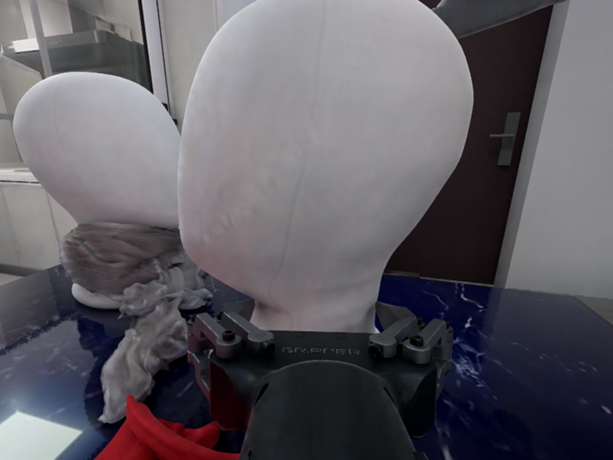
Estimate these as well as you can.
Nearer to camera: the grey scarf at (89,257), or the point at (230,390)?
the point at (230,390)
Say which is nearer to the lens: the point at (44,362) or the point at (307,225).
the point at (307,225)
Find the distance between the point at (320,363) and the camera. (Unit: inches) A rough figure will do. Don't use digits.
three inches
